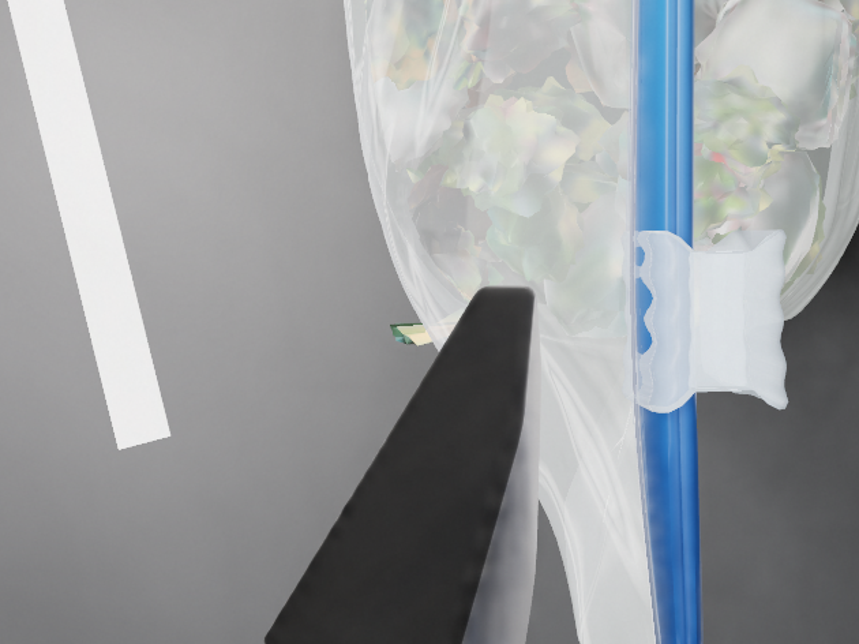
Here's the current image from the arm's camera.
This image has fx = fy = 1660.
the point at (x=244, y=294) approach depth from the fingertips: 100 millimeters
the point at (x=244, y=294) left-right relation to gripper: left
